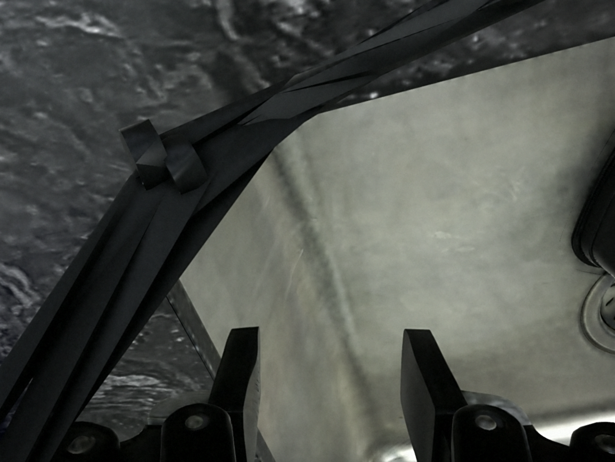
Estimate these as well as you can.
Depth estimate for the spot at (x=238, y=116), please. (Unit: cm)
About 6.9 centimetres from the camera.
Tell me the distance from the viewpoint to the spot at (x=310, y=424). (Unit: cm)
Its depth is about 33.3 centimetres.
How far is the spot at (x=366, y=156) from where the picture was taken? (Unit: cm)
31.6 centimetres or so.
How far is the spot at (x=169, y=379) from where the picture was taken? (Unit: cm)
The spot at (x=169, y=379) sits about 21.1 centimetres away.
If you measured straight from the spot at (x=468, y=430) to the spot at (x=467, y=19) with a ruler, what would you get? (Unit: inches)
Roughly 2.6 inches in a straight line.
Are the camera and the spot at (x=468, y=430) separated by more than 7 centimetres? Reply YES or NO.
YES.
